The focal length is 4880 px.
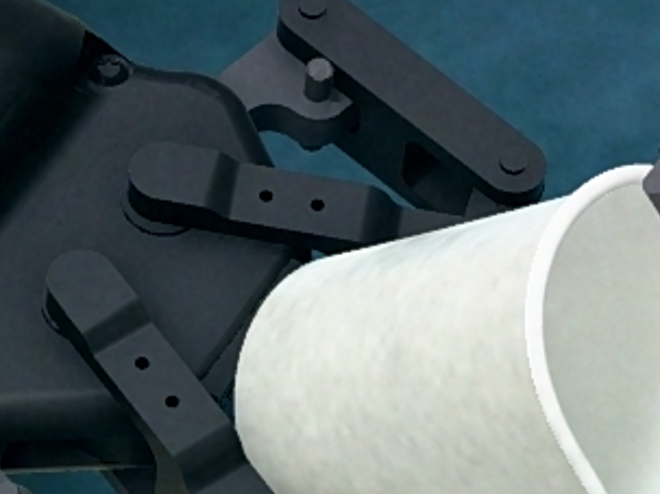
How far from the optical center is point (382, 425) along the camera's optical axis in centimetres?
79.3

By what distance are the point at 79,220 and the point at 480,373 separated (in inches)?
4.09

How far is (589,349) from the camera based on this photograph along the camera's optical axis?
2.727ft

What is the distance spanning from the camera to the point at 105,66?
866 millimetres

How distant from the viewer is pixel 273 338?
81.8 cm

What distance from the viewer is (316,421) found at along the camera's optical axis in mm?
806

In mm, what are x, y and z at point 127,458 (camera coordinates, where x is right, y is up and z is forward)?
(-35, -36, 838)

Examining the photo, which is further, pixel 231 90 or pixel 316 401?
pixel 231 90

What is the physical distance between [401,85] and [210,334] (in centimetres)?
6.2

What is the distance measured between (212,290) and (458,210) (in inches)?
2.25

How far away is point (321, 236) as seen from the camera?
84.1 cm

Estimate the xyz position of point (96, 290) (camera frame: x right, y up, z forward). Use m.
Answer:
(-0.040, -0.007, 0.829)

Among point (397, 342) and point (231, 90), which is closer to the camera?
point (397, 342)

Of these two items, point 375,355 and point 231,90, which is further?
point 231,90

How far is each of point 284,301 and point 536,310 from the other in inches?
3.02

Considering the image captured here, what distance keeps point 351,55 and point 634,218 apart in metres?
0.089

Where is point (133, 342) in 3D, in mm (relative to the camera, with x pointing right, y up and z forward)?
(-33, -16, 827)

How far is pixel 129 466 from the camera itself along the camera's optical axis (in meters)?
0.841

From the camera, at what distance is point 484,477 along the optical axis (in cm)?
78.2

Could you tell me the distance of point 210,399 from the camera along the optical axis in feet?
2.698
